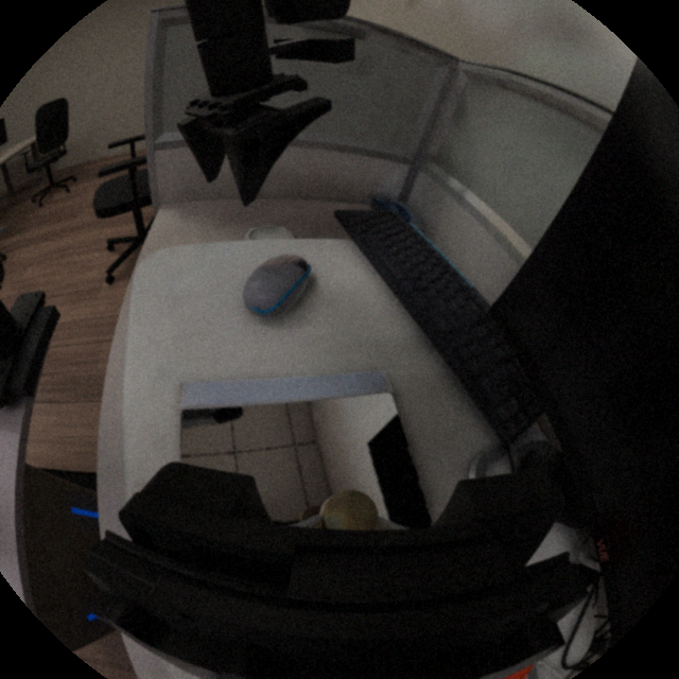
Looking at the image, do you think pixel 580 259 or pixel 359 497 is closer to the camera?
pixel 359 497

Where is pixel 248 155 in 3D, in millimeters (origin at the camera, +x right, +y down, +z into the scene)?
(-75, -152, 192)

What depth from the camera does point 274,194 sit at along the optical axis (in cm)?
58.3

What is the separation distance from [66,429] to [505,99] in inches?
67.66

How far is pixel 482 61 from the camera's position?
368 millimetres

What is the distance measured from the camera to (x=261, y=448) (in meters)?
0.210

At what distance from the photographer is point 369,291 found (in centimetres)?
36.8

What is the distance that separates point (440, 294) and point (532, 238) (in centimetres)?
20.6

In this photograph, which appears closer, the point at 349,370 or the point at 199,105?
the point at 199,105

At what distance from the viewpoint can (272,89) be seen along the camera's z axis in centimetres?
16.1

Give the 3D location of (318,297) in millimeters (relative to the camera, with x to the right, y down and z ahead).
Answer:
(-25, -51, 340)

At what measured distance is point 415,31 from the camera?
515 millimetres

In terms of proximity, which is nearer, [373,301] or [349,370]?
[349,370]

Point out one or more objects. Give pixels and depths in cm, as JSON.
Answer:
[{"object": "mouse", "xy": [260, 294], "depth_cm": 28.2}, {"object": "office chair", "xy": [119, 203], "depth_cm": 94.8}, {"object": "black keyboard", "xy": [425, 284], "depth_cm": 36.8}]

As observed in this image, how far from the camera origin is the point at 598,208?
13.7 centimetres

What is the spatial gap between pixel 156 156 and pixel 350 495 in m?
0.660

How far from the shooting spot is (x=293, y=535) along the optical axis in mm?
32

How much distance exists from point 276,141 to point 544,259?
0.256 m
